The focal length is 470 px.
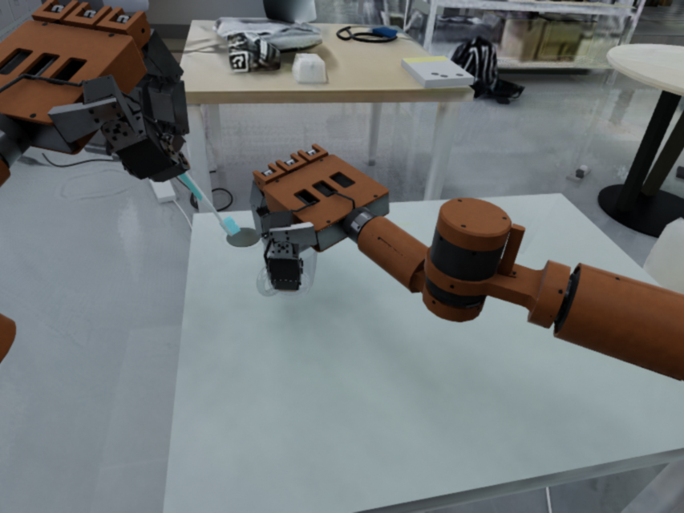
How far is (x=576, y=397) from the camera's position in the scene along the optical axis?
0.619 m

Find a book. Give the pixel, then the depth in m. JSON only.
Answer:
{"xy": [428, 72], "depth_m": 1.675}

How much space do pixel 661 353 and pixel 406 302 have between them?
0.410 m

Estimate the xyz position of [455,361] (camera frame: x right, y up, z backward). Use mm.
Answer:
(160, -149, -660)

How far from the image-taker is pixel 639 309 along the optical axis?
0.378 m

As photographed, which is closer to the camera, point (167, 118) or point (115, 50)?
point (115, 50)

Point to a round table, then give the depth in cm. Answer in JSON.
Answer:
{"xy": [673, 83], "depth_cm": 188.2}

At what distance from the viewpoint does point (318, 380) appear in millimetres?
626

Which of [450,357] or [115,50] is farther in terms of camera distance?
[450,357]

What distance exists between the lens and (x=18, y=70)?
420 mm

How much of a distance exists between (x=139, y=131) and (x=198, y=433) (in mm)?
348

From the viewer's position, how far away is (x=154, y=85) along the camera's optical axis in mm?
533

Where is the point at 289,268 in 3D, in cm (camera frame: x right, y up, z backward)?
(-6.5, -1.6, -59.0)

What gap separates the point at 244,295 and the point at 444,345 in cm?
31.8

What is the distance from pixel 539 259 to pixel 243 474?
62.9 centimetres

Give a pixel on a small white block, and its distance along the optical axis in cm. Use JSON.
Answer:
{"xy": [313, 74], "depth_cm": 157.5}

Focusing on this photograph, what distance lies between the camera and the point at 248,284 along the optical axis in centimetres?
77.2

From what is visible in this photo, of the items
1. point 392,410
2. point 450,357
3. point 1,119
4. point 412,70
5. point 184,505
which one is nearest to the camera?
point 1,119

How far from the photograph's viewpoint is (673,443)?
57.1 cm

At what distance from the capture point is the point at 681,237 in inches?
55.03
